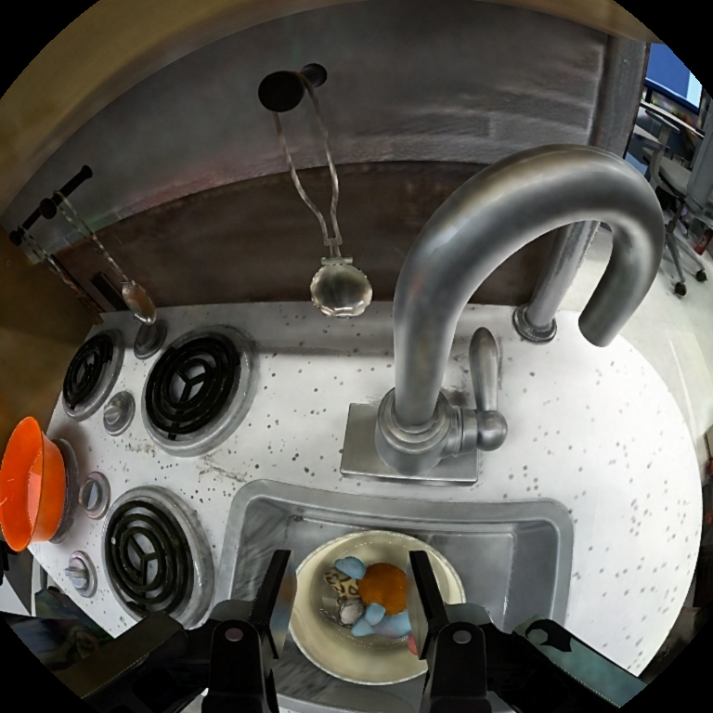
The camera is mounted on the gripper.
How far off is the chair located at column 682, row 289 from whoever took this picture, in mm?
803
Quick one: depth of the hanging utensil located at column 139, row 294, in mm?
223
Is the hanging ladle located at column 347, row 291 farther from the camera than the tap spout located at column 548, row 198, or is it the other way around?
hanging ladle
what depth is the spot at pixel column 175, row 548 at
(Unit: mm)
171
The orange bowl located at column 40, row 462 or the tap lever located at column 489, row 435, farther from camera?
orange bowl
